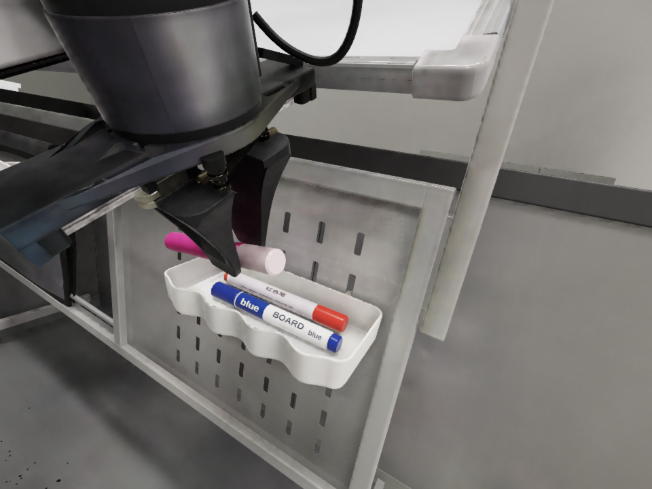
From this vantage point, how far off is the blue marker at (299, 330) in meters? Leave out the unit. 0.255
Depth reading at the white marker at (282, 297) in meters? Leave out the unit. 0.292
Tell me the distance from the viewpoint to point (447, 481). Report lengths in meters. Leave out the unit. 0.643
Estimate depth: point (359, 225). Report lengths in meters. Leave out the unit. 0.269
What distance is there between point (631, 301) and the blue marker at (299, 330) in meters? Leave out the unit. 0.506
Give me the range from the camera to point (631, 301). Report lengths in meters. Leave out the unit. 0.446
